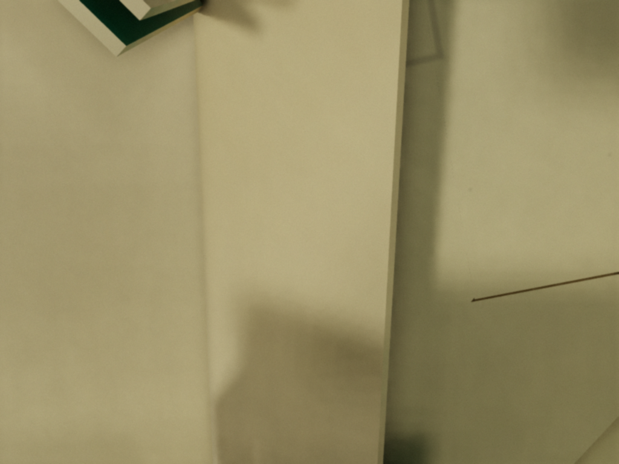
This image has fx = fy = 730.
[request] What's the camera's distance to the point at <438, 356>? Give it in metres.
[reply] It's roughly 0.130 metres from the lens.
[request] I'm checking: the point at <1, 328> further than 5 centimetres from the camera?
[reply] Yes
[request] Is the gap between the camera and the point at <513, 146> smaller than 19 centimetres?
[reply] Yes
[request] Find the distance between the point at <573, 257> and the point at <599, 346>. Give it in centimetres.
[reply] About 1.8 centimetres.
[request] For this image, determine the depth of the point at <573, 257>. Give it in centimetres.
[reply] Maybe 12.2 centimetres.
